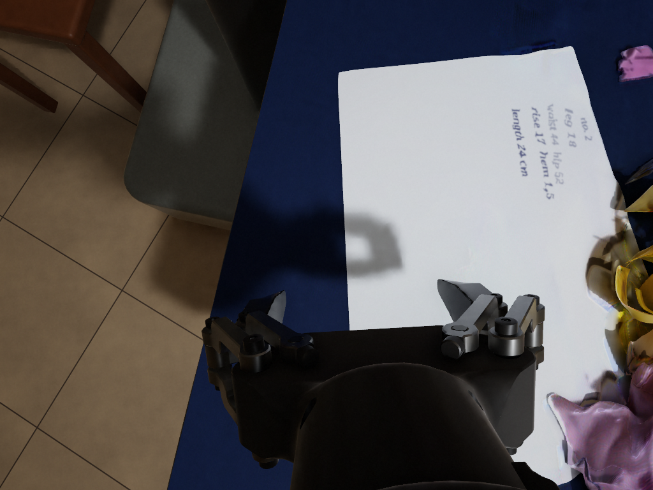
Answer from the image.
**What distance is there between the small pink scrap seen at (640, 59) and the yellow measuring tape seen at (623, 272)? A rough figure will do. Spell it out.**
sixteen centimetres

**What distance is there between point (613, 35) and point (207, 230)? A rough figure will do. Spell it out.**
ninety-four centimetres

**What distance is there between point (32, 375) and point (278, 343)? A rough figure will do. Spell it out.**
one hundred twenty-one centimetres

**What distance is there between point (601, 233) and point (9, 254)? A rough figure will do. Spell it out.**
one hundred thirty-two centimetres

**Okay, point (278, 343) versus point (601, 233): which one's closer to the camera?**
point (278, 343)

